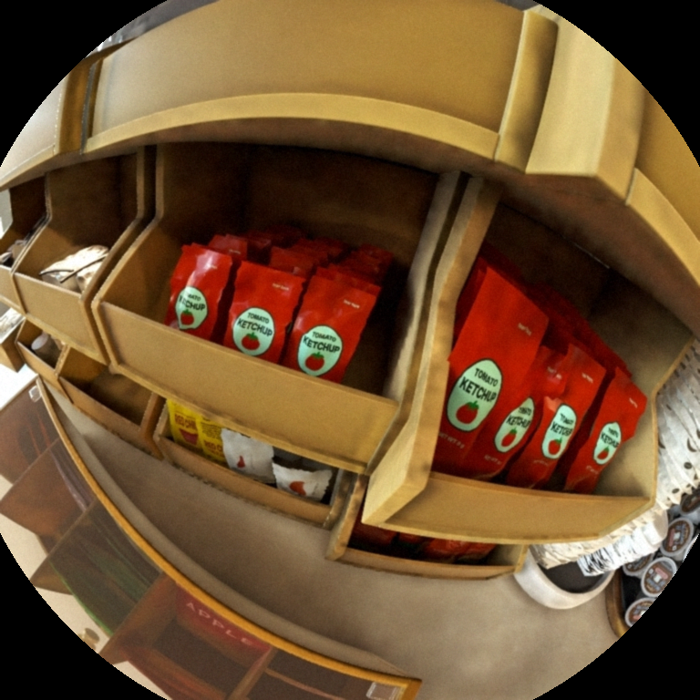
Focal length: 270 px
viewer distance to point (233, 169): 169 millimetres
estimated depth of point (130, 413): 226 millimetres
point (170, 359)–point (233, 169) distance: 160 millimetres
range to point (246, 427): 119 millimetres
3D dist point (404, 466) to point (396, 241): 176 millimetres
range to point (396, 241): 202 millimetres
